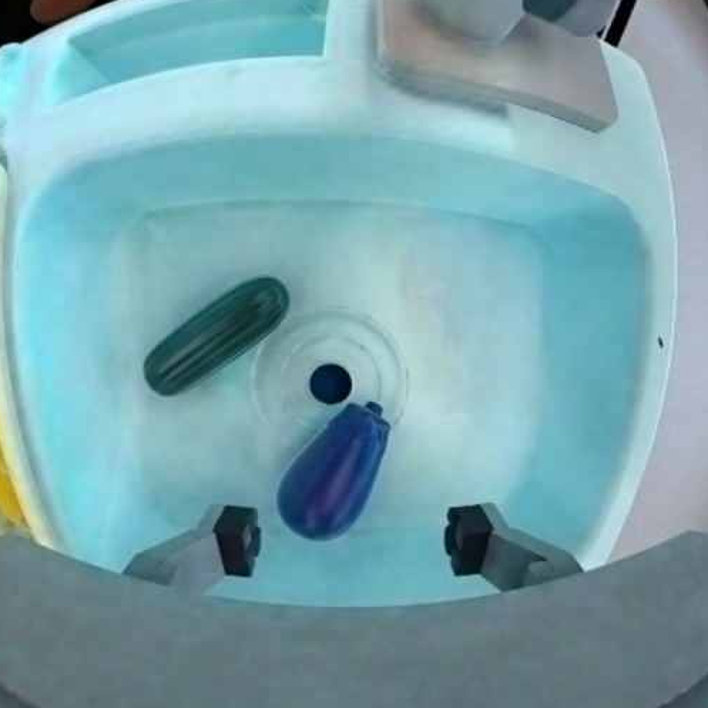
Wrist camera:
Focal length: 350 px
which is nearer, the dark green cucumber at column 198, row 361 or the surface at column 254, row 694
The surface at column 254, row 694.
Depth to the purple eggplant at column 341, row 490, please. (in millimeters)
119 mm.
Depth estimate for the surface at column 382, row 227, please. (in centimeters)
13.7 cm.
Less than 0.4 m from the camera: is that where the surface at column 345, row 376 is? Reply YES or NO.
YES.
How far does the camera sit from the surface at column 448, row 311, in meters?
0.146 m.
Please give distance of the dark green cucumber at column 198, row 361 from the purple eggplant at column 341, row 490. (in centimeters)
6.8 cm.
